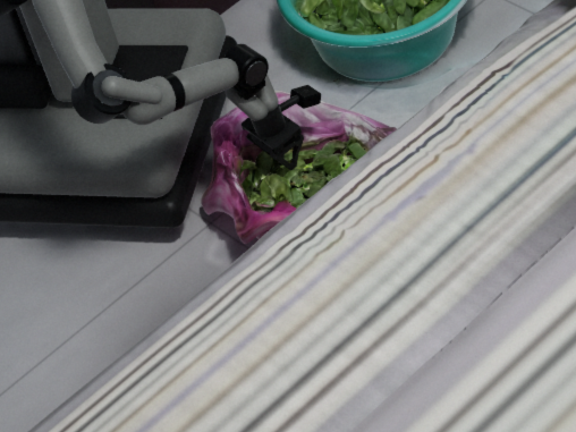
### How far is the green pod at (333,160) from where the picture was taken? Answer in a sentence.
The photo places the green pod at (333,160) at a depth of 334 centimeters.

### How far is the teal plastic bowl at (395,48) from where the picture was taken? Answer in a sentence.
The photo places the teal plastic bowl at (395,48) at a depth of 351 centimeters.

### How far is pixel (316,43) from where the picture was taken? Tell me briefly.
The photo places pixel (316,43) at a depth of 359 centimeters.

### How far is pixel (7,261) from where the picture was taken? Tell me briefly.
The photo places pixel (7,261) at a depth of 346 centimeters.

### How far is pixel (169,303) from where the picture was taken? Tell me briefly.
The photo places pixel (169,303) at a depth of 331 centimeters.

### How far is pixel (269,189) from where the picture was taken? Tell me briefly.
The photo places pixel (269,189) at a depth of 328 centimeters.

